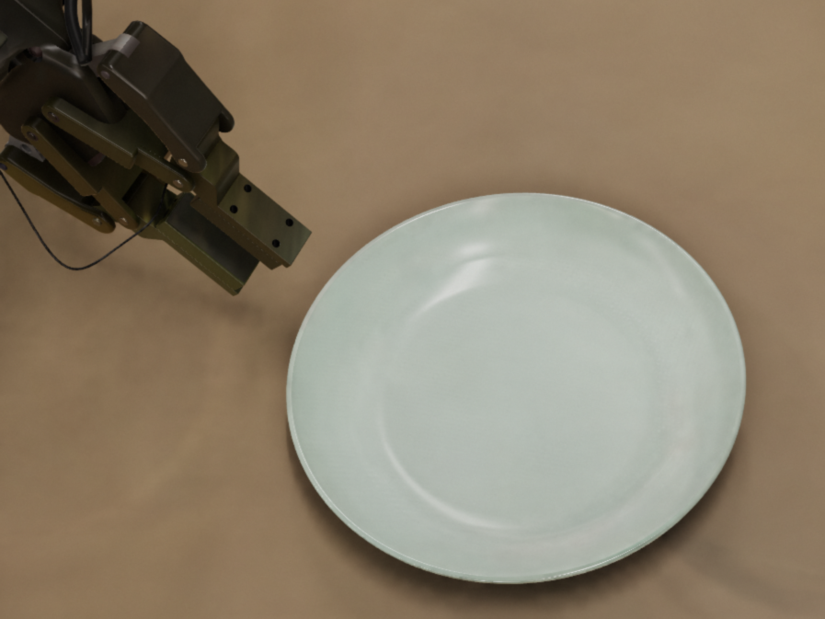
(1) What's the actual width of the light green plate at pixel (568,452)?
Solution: 19.9 centimetres.
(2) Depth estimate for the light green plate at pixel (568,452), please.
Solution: 72.6 centimetres.
